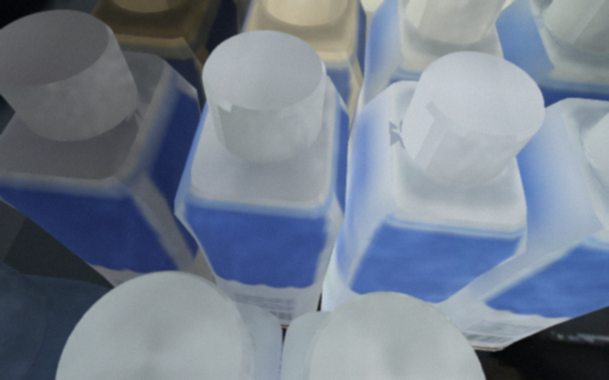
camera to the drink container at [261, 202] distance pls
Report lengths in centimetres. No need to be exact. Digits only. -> 9
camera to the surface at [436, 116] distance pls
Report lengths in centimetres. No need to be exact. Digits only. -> 8
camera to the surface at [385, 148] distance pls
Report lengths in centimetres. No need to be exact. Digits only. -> 10
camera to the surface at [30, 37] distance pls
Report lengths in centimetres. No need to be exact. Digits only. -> 9
